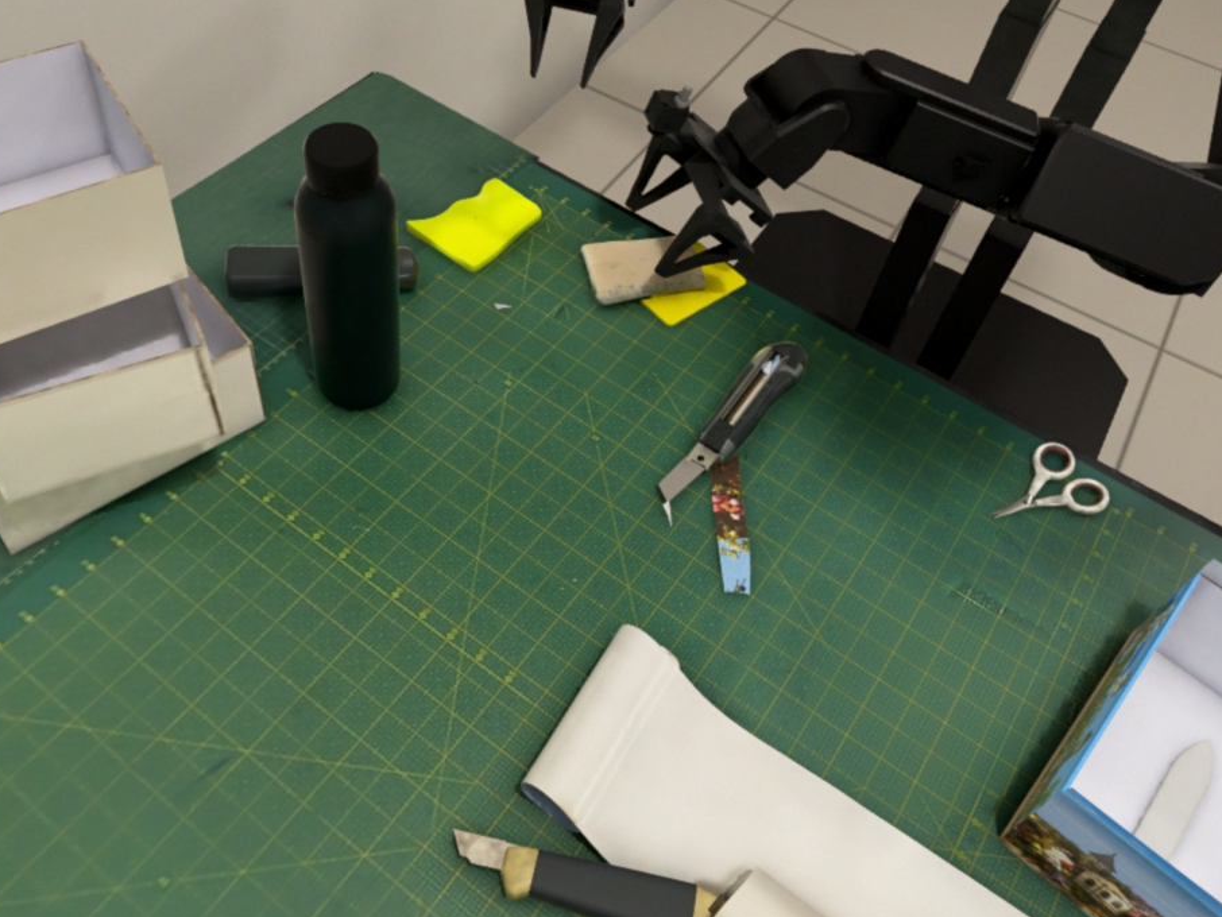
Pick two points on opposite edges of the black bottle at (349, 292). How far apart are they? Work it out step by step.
Physical size ≈ 6.8 cm
Edge pixels: (304, 294), (399, 290)
Size in pixels = √((399 - 304)² + (294 - 290)²) = 95 px
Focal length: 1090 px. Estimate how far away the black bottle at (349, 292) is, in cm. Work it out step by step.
Depth = focal length × physical size / size in pixels = 1090 × 6.8 / 95 = 78.0 cm
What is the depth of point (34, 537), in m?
0.778
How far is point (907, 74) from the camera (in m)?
0.870
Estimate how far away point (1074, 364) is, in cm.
169.1
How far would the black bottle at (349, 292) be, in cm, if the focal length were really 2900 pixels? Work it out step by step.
Depth = focal length × physical size / size in pixels = 2900 × 6.8 / 95 = 207.6 cm
